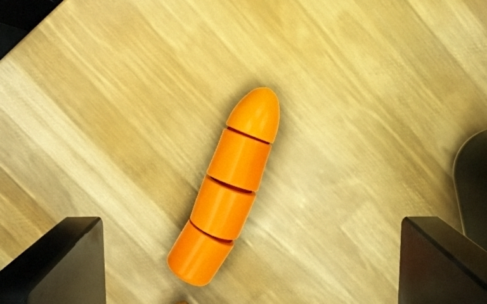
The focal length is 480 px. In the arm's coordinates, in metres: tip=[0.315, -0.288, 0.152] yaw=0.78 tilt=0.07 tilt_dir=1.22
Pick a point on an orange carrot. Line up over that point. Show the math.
Orange carrot: pixel (214, 214)
Where the gripper would land: (225, 148)
Error right in the image ≈ -0.008 m
Error up in the image ≈ -0.040 m
Image right, in the arm's axes = (cos(yaw), sin(yaw)) = (cos(0.78), sin(0.78)) = (0.711, 0.703)
Image up, in the arm's axes = (-sin(yaw), cos(yaw)) = (-0.703, 0.711)
Move = error right × image right + error up × image up = -0.008 × (0.711, 0.703) + (-0.040) × (-0.703, 0.711) = (0.022, -0.034) m
Goal = tip + move = (0.315, -0.288) + (0.022, -0.034) = (0.337, -0.322) m
Length of the move = √(0.022² + (-0.034)²) = 0.040 m
Lined up already (within 0.02 m)? 0.040 ≥ 0.02, so no
